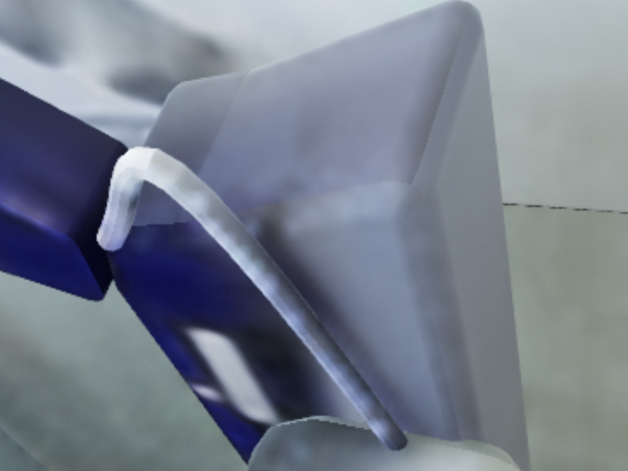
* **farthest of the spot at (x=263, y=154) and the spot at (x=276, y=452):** the spot at (x=276, y=452)
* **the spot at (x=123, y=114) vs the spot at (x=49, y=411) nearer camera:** the spot at (x=123, y=114)
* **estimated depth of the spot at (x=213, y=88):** 22.3 cm
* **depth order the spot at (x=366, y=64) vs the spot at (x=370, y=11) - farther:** the spot at (x=370, y=11)
